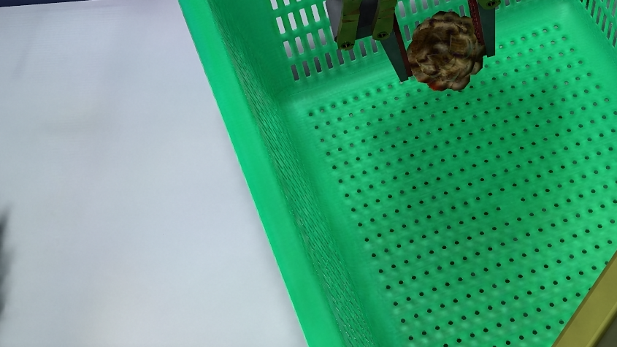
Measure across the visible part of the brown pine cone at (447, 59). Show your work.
Actual size ≈ 4.5 cm
Edge pixels: (428, 19), (462, 89)
Apparent size = √((462 − 428)² + (89 − 19)²) = 78 px
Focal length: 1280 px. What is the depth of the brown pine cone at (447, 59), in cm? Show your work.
Depth = focal length × actual size ÷ apparent size = 1280 × 4.5 ÷ 78 = 73.8 cm
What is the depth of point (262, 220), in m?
0.592
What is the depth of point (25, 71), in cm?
84.6
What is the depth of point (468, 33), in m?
0.721
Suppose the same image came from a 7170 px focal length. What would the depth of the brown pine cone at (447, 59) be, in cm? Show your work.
Depth = focal length × actual size ÷ apparent size = 7170 × 4.5 ÷ 78 = 413.7 cm
